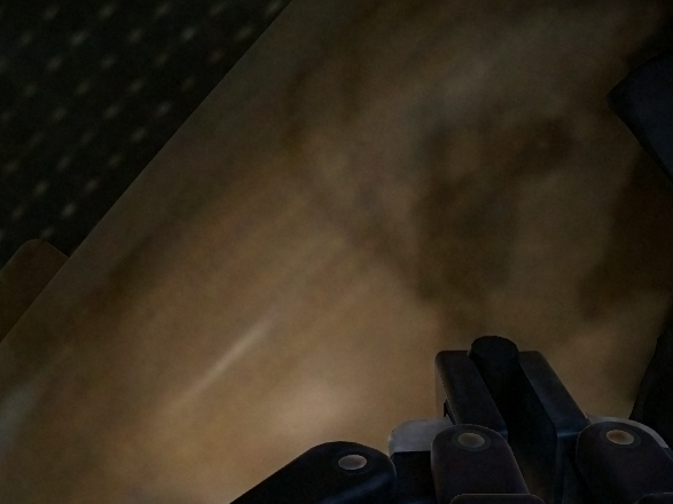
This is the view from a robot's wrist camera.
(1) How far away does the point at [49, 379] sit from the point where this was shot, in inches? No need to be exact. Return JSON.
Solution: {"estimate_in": 8}
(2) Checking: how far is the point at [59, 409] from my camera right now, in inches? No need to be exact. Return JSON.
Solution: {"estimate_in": 8}
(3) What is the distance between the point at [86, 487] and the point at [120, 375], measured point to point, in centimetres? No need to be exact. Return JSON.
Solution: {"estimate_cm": 3}
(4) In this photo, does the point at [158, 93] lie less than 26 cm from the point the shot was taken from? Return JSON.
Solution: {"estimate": false}
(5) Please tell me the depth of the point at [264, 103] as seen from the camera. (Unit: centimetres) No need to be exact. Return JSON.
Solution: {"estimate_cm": 21}
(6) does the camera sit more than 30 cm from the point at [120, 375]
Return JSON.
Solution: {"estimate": false}
